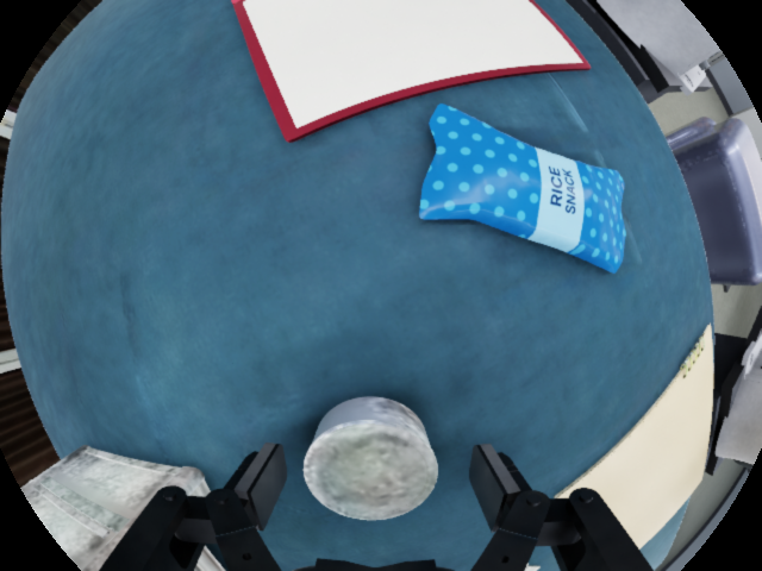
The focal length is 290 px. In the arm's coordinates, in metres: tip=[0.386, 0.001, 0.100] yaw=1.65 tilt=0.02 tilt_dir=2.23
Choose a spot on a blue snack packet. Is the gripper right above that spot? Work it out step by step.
Blue snack packet: pixel (468, 176)
Spot straight below the gripper: (377, 442)
Error right in the picture ≈ 0.040 m
Error up in the picture ≈ 0.127 m
Picture right, in the arm's axes = (cos(yaw), sin(yaw)) = (cos(1.65), sin(1.65)) = (-0.079, 0.997)
Picture up, in the arm's axes = (-sin(yaw), cos(yaw)) = (-0.997, -0.079)
Move = error right × picture right + error up × picture up = 0.040 × (-0.079, 0.997) + 0.127 × (-0.997, -0.079) = (-0.130, 0.030) m
Target = tip + move = (0.386, 0.001) + (-0.130, 0.030) = (0.256, 0.031) m
Distance to move = √((-0.130)² + 0.030²) = 0.133 m
Lined up (within 0.02 m)? 0.133 ≥ 0.02, so no
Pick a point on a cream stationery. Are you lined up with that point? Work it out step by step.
Cream stationery: pixel (645, 466)
Spot straight below the gripper: (377, 442)
Error right in the picture ≈ 0.231 m
Error up in the picture ≈ -0.080 m
Picture right, in the arm's axes = (cos(yaw), sin(yaw)) = (cos(1.65), sin(1.65)) = (-0.079, 0.997)
Picture up, in the arm's axes = (-sin(yaw), cos(yaw)) = (-0.997, -0.079)
Move = error right × picture right + error up × picture up = 0.231 × (-0.079, 0.997) + (-0.080) × (-0.997, -0.079) = (0.062, 0.237) m
Target = tip + move = (0.386, 0.001) + (0.062, 0.237) = (0.448, 0.238) m
Distance to move = √(0.062² + 0.237²) = 0.245 m
Lined up (within 0.02 m)? 0.245 ≥ 0.02, so no
